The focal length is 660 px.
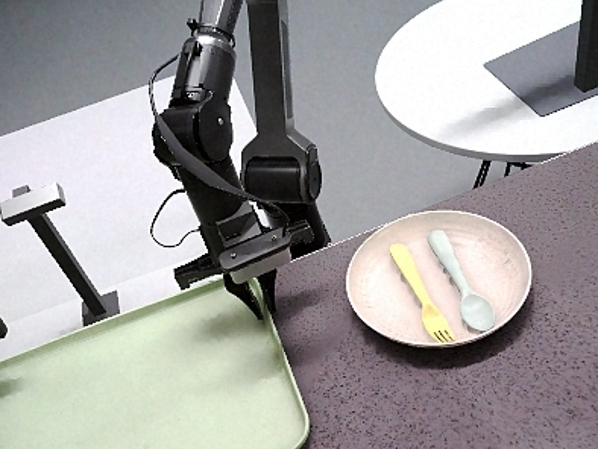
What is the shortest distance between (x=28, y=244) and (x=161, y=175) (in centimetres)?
26.4

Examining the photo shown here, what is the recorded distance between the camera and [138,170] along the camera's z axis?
1228 mm

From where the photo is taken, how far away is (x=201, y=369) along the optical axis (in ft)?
2.436

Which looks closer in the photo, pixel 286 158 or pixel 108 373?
pixel 108 373

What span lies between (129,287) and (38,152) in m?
0.491

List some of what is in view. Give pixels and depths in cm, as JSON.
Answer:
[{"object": "spoon", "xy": [478, 305], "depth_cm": 71.2}, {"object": "round plate", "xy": [371, 275], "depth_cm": 78.0}, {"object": "yellow fork", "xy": [406, 267], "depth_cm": 76.4}, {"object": "light green rectangular tray", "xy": [138, 393], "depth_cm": 73.6}]

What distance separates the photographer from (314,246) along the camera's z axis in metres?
0.935

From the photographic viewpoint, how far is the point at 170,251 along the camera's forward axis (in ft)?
3.464

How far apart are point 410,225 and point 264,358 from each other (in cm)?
23.9

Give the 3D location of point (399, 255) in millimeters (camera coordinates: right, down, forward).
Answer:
(117, 37, 780)

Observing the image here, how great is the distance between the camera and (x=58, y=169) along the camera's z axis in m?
1.285

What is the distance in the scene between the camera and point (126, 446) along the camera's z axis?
688mm

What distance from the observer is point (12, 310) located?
1030 mm

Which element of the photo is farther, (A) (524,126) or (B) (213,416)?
(A) (524,126)

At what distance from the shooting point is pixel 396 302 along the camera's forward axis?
74.8cm

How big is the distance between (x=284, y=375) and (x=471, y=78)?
78.2cm

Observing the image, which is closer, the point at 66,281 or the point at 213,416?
the point at 213,416

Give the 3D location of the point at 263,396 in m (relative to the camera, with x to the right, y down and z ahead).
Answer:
(-0.038, 0.185, 0.699)
